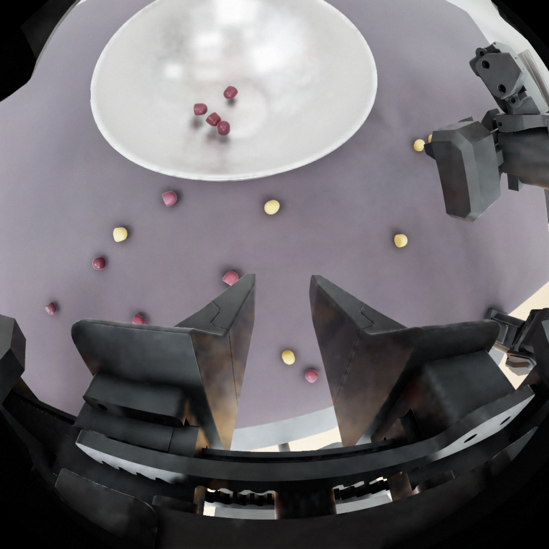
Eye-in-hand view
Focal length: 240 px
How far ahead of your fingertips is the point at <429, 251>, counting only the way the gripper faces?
~5.1 in.

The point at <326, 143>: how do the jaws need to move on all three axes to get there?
Right 1.4 in, then up 2.7 in, then forward 3.4 in.

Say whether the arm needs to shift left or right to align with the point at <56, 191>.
Left.

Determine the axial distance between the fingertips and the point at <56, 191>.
~4.6 in.

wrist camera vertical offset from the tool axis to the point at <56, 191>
Up 2.1 in.

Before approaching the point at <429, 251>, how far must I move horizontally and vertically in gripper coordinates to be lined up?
Right 7.1 in, then down 1.4 in.

